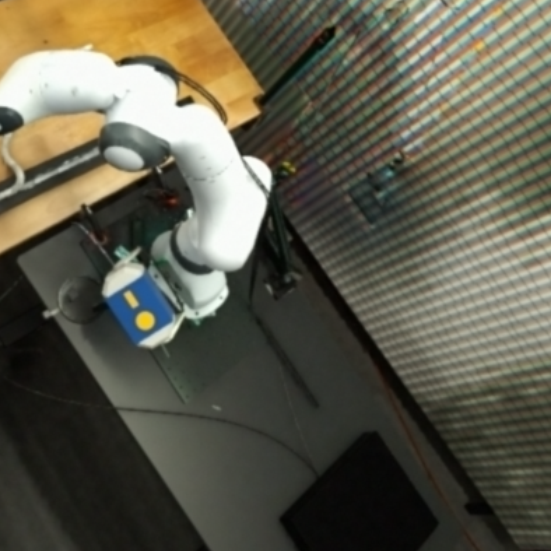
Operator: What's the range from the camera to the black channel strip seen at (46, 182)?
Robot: 1.60 m
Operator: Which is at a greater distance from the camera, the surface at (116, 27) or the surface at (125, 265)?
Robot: the surface at (116, 27)
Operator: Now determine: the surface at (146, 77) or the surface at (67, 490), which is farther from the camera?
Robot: the surface at (67, 490)
